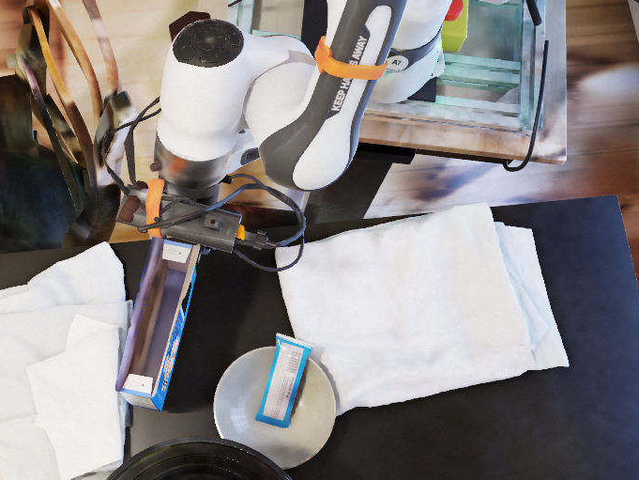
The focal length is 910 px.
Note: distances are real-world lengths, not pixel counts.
What distance separates point (x=115, y=66) from point (x=296, y=369)?
0.47 m
Find the depth of the white cloth at (x=0, y=352).
1.23 m
Is point (x=456, y=192) further back in the scene than the blue box at (x=143, y=350)?
yes
I want to know how far point (x=456, y=192) is from the white cloth at (x=0, y=352).
1.30 m
Could you work out the distance between point (x=273, y=318) and the blue box at (x=143, y=350)?
0.22 m
